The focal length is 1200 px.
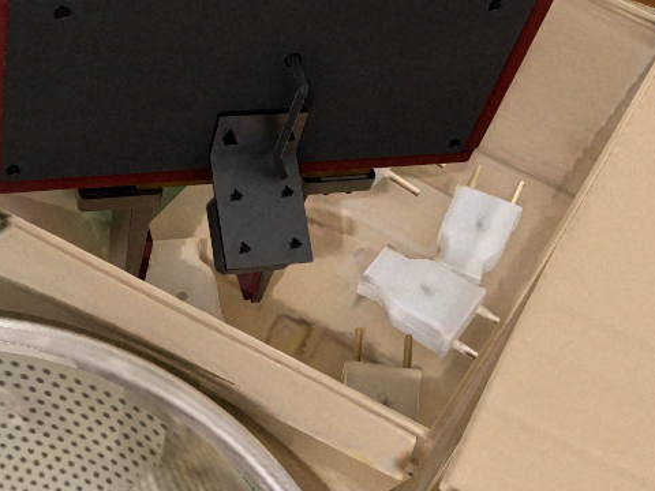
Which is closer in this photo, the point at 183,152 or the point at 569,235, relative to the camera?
the point at 183,152

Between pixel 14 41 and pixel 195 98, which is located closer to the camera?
pixel 14 41

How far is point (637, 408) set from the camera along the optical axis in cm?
34.1

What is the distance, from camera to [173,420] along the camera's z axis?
345 millimetres

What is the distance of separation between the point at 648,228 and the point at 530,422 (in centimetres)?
8.1

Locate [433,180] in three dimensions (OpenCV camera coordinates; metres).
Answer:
(0.045, -0.027, 0.508)

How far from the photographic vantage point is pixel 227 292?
46.3cm

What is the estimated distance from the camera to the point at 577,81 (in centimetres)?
46.8

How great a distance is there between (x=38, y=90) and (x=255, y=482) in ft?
0.40

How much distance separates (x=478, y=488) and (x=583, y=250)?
8.8 centimetres

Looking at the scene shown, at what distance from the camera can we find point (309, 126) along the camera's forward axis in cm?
35.8

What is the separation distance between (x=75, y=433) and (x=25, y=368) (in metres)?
0.03

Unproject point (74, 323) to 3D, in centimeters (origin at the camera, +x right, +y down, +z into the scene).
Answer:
(-7.7, 2.4, 36.2)

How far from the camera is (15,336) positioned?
34.9 cm

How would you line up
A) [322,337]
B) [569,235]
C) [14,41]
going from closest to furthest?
[14,41] < [569,235] < [322,337]

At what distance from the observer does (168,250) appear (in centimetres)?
45.4

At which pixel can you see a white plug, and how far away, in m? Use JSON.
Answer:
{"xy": [422, 299], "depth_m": 0.453}

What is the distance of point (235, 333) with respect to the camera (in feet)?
1.13
